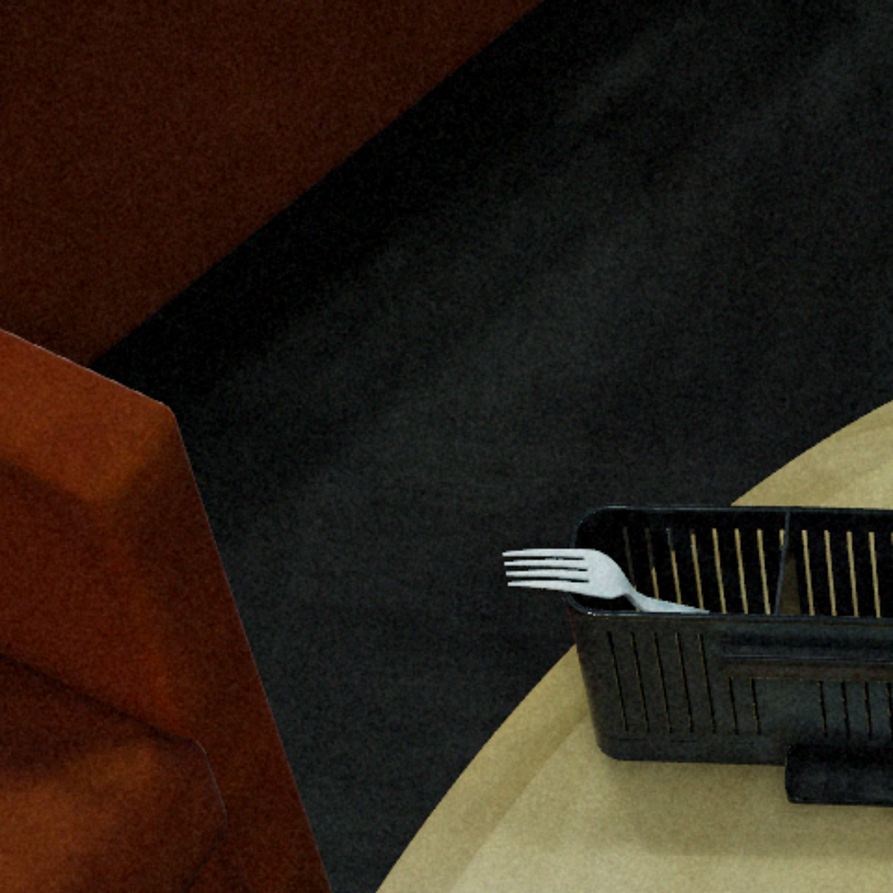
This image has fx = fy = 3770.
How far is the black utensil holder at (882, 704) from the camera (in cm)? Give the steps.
True size ≈ 13.8 cm
Edges: (859, 805), (869, 508)
Size in the image = sqrt((869 - 859)^2 + (805 - 508)^2) = 297 px
Distance from the camera = focal length * true size / size in the image = 3770 * 13.8 / 297 = 175.2 cm
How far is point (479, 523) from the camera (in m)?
2.532
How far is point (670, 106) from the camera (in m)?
2.760
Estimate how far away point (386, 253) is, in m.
2.700
